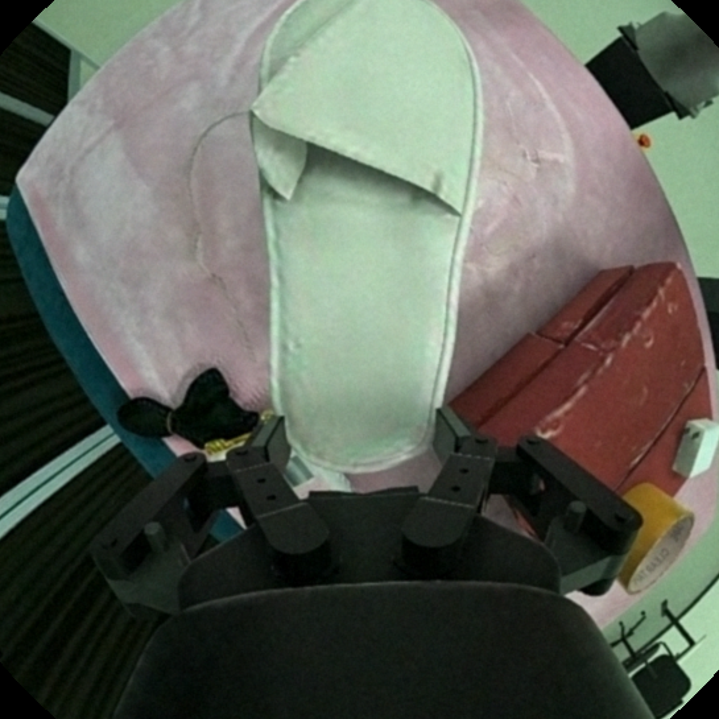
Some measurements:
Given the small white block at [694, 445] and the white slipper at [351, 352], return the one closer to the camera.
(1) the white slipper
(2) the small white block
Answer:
(1)
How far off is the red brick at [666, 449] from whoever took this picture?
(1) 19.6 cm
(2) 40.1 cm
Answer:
(1)
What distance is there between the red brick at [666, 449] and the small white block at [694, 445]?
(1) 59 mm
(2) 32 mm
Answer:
(2)
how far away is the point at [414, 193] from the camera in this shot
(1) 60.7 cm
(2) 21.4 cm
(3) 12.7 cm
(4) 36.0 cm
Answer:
(3)
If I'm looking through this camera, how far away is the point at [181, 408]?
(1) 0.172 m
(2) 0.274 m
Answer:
(2)
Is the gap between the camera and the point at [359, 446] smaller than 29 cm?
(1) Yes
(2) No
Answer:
(1)
